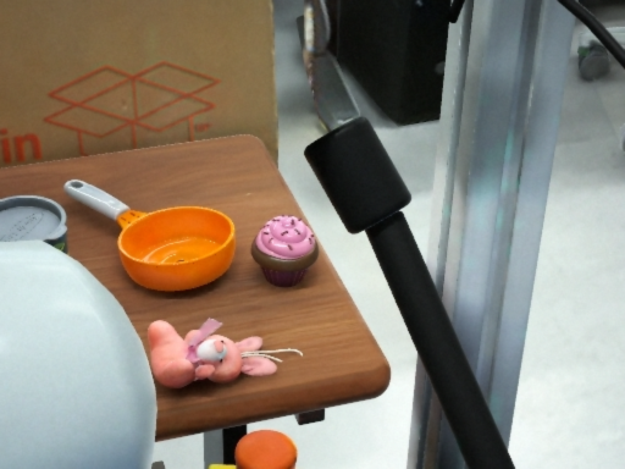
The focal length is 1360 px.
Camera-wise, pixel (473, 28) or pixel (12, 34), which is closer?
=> pixel (473, 28)
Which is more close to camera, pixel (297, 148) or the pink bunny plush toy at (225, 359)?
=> the pink bunny plush toy at (225, 359)
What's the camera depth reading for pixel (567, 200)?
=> 253.5 cm
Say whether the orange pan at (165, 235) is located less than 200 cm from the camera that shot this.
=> yes
